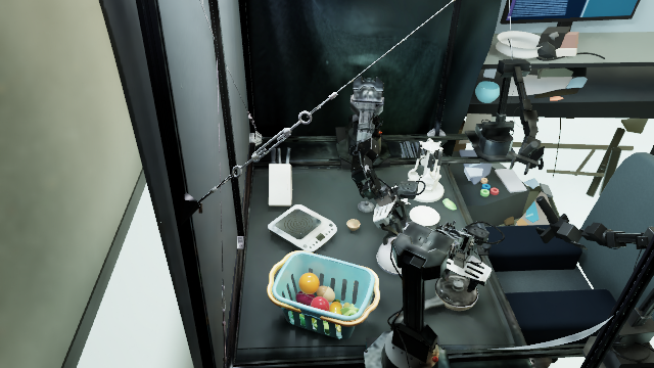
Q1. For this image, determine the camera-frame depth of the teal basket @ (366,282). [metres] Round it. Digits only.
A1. 1.3

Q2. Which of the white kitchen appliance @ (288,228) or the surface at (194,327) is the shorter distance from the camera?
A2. surface at (194,327)

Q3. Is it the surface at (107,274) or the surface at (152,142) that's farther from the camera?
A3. surface at (107,274)

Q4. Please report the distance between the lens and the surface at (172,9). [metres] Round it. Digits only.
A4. 0.8

